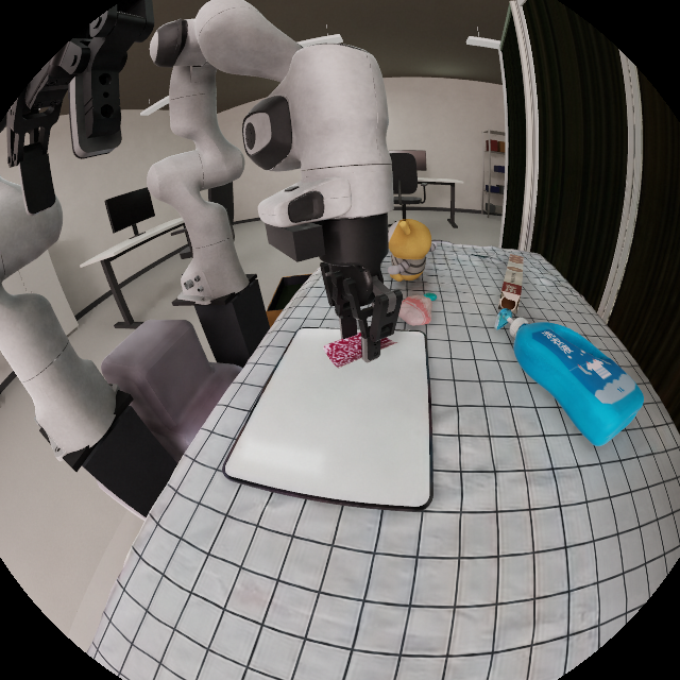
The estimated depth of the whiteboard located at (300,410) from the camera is 33.8 cm.
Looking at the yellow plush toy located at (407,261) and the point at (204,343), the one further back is the point at (204,343).
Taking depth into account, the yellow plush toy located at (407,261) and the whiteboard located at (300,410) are 40.3 cm apart.
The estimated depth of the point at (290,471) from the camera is 26.7 cm.
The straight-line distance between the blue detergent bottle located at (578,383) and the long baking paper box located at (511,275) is 36.6 cm.
